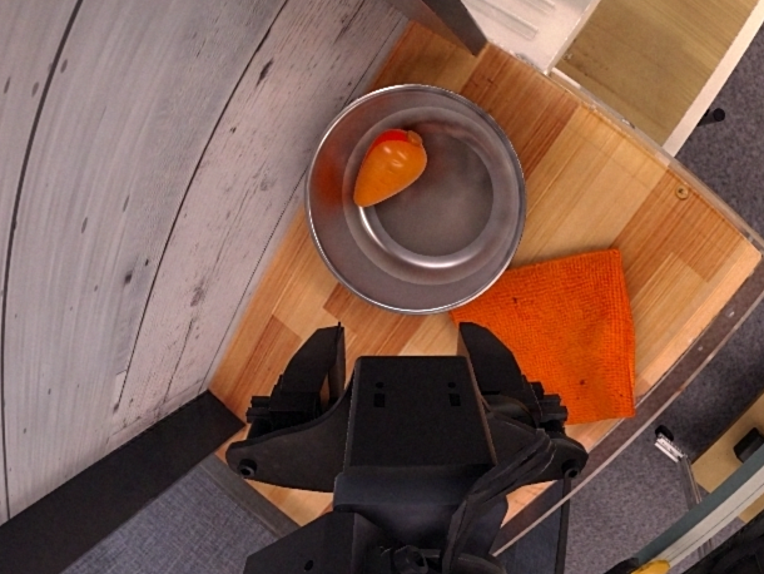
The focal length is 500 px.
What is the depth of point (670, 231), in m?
0.249
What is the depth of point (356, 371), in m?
0.112
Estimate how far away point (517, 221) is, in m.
0.234
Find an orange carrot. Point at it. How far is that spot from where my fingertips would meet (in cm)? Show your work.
Where the fingertips would meet: pixel (400, 352), depth ≈ 19.0 cm
Orange carrot: pixel (387, 156), depth ≈ 25.8 cm
Ahead = object depth - fingertip depth = 25.8 - 19.0 = 6.8 cm
Right of the fingertips ≈ -0.5 cm
Down from the fingertips ≈ -9.6 cm
Straight-line distance = sqrt(ahead^2 + right^2 + down^2) = sqrt(6.8^2 + (-0.5)^2 + (-9.6)^2) = 11.8 cm
